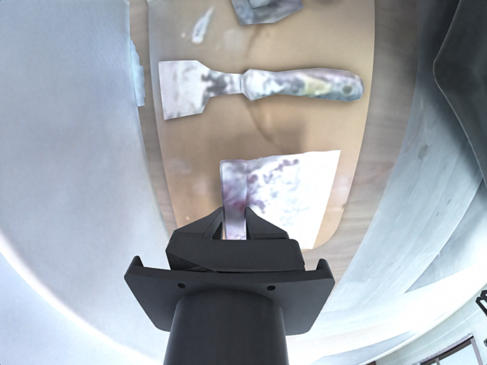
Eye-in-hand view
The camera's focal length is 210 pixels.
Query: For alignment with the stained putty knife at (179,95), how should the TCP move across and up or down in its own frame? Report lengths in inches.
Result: left: 2.1 and up: 4.0
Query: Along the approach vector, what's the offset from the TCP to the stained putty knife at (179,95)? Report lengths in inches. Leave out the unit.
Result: 1.7
